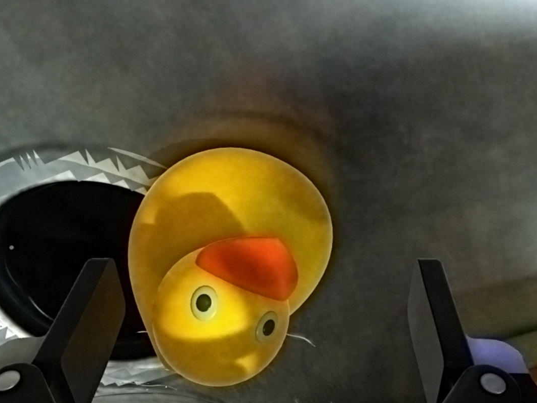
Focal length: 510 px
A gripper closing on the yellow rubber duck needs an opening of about 59 millimetres.
